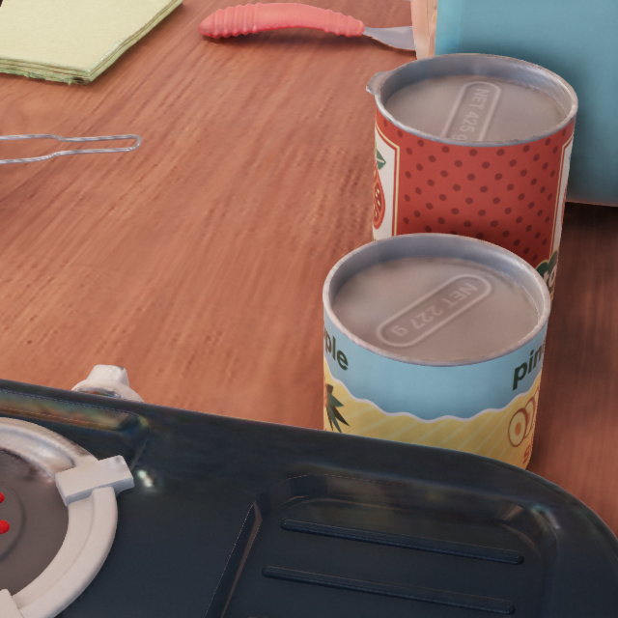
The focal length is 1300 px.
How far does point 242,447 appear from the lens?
339 mm

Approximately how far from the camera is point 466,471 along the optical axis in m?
0.331

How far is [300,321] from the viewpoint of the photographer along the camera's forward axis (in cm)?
46.1

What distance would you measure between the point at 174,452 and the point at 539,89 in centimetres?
19.1

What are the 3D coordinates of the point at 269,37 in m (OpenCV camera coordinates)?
(-0.020, -0.138, 0.661)

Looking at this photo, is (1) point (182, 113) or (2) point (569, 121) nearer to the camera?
(2) point (569, 121)

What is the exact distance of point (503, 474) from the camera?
1.084ft

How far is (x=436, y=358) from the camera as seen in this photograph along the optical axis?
36.4 cm

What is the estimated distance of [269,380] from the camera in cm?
43.4

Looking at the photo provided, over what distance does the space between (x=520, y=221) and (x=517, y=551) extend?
138 mm

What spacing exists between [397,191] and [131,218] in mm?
137

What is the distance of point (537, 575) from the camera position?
0.308 m

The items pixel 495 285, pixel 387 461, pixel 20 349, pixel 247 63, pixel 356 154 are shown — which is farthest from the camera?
pixel 247 63

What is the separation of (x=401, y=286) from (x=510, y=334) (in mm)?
39

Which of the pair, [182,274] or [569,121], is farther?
[182,274]

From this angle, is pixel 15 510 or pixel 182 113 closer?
pixel 15 510

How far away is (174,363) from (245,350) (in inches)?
0.99

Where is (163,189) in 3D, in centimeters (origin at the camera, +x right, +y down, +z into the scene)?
(-6.0, -4.9, 53.7)

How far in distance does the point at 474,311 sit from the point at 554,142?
66mm

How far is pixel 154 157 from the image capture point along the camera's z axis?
0.559 metres

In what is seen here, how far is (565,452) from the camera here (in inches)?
15.91

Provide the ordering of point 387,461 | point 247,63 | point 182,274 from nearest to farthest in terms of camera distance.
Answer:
point 387,461, point 182,274, point 247,63

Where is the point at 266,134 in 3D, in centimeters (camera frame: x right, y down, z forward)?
(-1.9, -7.7, 57.5)
